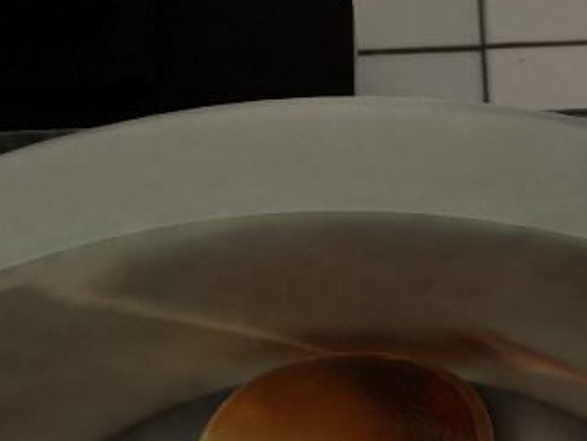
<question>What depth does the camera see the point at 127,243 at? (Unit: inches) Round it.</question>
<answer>About 4 inches.</answer>
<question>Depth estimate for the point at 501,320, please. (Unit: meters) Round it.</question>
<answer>About 0.13 meters.</answer>
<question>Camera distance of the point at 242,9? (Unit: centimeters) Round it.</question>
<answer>The depth is 73 centimeters.</answer>
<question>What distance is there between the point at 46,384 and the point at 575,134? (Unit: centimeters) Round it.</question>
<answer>That's roughly 9 centimeters.</answer>
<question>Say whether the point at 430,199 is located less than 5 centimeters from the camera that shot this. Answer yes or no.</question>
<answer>No.</answer>
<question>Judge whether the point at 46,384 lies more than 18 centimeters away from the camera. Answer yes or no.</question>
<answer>No.</answer>
